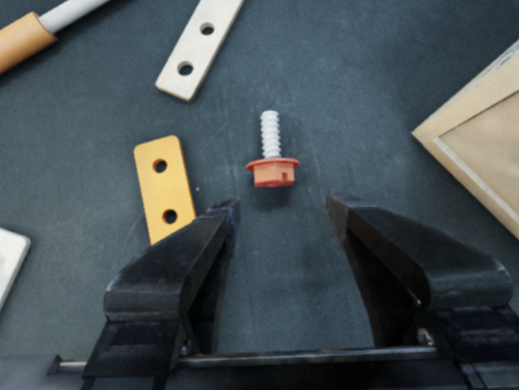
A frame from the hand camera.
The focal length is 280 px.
[request] Quick one: lateral offset from the jaws to the long pale board at <217, 7> (centimetres)?
[reply] Left 4.3 centimetres
[request] Is 10 centimetres more than the distance from the fingertips to the screwdriver at <29, 33>? Yes or no?
[reply] No
[request] Is the robot's tool lined up with the yellow-orange board at <164, 188>, allowing 4 centimetres of error? Yes or no?
[reply] No
[request] How much left-right adjustment before the fingers are lined up with pixel <204, 91> (centimetres)?
[reply] Left 5.2 centimetres
[request] How far forward along the tool axis does the yellow-orange board at <164, 188> sit relative to the gripper's fingertips (centimetres)?
[reply] 3.8 centimetres
[request] Is the toy screw at <277, 175> less than 1 centimetre from where the fingers end? Yes or no?
[reply] No
